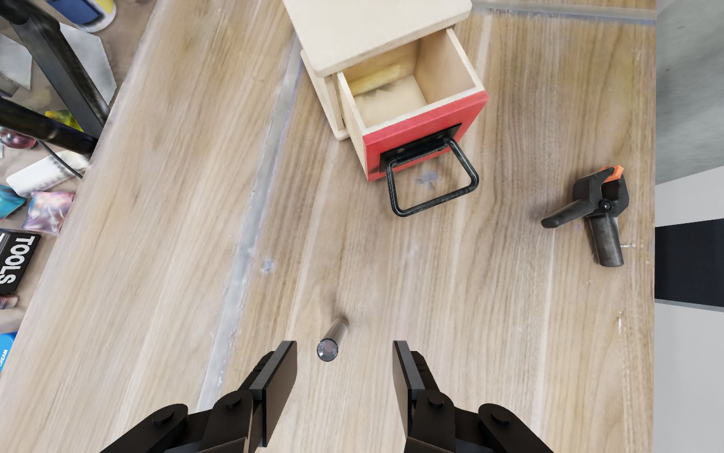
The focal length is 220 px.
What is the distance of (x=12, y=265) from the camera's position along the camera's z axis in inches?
15.87

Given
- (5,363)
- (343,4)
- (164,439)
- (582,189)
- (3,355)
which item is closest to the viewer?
(164,439)

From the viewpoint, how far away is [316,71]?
0.626 ft

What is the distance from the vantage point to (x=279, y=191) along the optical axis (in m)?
0.292

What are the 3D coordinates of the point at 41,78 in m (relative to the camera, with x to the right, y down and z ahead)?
(-0.723, -0.332, 0.498)

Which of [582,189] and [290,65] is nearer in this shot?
[582,189]

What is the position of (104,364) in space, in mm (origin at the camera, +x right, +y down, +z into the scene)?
(-314, 168, 269)

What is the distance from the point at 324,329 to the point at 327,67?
0.268 m

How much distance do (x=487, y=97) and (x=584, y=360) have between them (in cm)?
29.2

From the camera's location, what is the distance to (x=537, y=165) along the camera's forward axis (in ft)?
0.907

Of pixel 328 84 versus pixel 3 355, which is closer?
pixel 328 84

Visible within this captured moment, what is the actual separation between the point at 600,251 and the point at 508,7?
353 mm

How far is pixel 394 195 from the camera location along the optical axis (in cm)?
22.8

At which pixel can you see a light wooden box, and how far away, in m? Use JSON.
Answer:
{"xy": [401, 93], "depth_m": 0.289}

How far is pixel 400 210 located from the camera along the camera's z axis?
230mm

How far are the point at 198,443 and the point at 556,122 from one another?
420 mm

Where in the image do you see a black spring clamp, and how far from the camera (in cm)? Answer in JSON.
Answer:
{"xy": [597, 193], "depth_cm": 24.0}

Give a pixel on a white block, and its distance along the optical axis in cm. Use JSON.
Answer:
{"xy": [30, 175], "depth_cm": 43.8}

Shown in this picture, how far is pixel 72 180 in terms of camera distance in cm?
44.9

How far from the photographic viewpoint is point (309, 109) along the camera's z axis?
1.015 ft
